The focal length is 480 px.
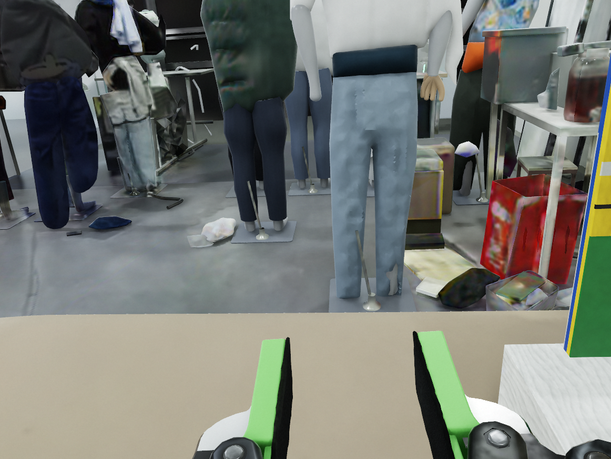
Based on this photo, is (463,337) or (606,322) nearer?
(606,322)

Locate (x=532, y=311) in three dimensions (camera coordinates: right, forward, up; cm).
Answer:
(20.1, 42.4, -7.2)

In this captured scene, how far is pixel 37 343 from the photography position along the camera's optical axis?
42.2 cm

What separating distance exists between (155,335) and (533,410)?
0.305 metres

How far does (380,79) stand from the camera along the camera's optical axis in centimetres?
179.8

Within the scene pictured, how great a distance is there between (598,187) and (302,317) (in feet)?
0.924

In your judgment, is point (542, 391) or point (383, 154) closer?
point (542, 391)

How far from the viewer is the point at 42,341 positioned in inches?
16.74

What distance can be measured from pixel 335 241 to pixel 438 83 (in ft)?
2.512

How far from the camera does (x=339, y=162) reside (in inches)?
75.81

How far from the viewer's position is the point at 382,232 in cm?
205.8

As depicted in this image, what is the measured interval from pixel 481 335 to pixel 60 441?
0.321m

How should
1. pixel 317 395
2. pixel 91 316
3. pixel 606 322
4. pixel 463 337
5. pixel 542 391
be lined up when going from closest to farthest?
1. pixel 606 322
2. pixel 542 391
3. pixel 317 395
4. pixel 463 337
5. pixel 91 316

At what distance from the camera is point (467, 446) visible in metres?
0.107

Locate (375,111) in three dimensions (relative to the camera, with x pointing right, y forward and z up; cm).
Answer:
(26.3, 179.6, 44.3)

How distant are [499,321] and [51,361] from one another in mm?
378

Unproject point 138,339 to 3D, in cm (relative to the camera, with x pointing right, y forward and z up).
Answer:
(-14.6, 41.9, -9.6)

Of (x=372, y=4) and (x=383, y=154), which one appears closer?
(x=372, y=4)

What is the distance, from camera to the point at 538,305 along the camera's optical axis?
6.054 feet

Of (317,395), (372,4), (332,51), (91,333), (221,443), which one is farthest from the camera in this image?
(332,51)

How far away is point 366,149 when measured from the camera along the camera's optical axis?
1.885 meters

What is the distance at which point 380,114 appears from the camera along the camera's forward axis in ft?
5.903

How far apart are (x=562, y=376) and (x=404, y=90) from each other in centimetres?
165.6
